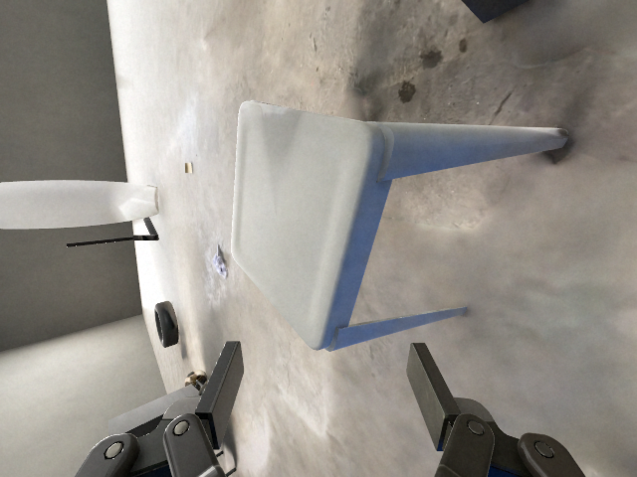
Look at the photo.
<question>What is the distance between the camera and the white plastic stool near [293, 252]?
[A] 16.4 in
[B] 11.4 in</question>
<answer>[A]</answer>
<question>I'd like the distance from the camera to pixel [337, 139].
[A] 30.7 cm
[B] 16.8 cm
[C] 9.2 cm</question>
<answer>[A]</answer>
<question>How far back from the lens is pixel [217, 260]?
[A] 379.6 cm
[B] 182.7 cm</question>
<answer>[B]</answer>
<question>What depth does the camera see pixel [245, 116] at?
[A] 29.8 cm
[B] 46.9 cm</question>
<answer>[B]</answer>
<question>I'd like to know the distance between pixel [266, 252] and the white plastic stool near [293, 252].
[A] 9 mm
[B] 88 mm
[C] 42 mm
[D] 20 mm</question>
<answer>[B]</answer>
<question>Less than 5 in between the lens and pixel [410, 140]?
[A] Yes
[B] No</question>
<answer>[B]</answer>
